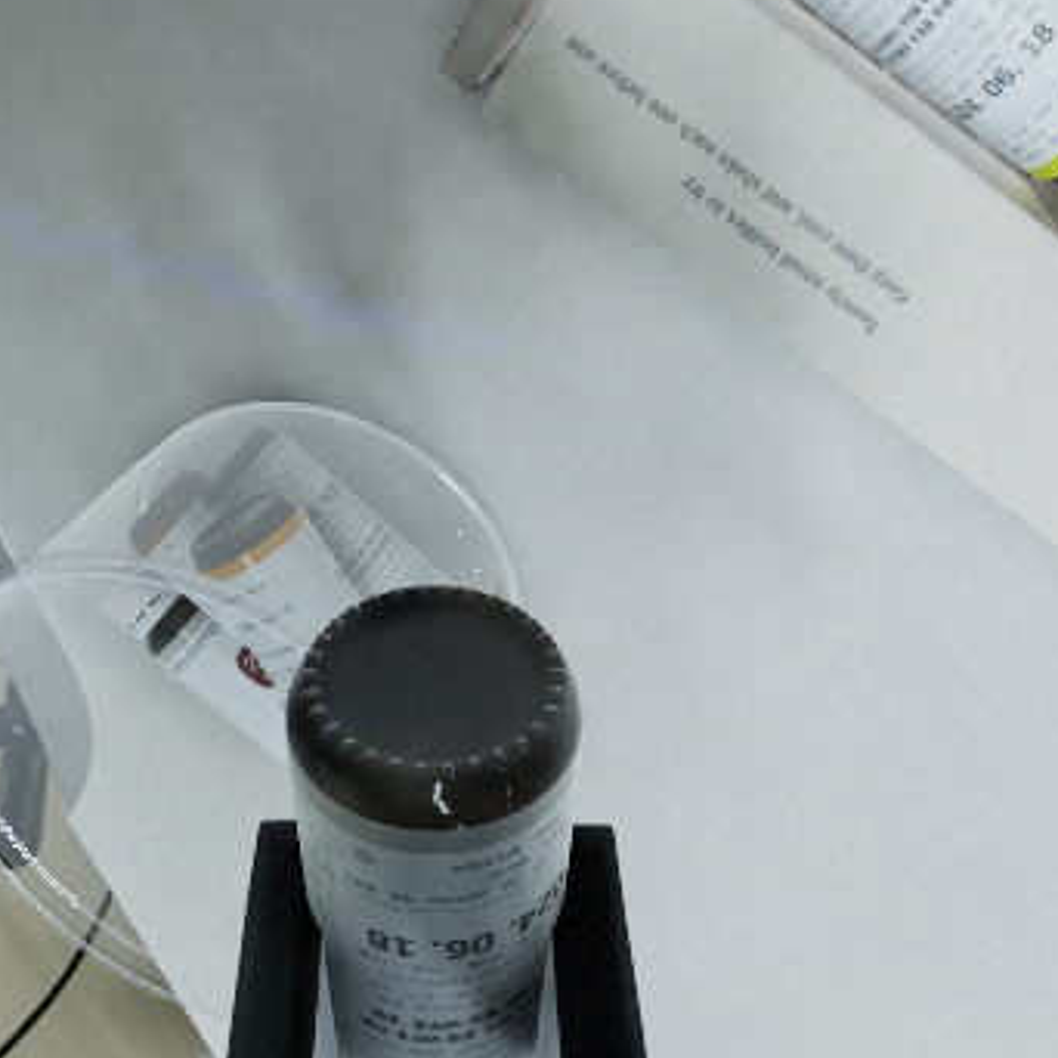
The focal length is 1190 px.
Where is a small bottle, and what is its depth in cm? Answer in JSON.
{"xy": [477, 830], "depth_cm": 8.8}
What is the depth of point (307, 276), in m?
0.24
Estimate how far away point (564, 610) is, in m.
0.27
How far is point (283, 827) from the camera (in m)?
0.11
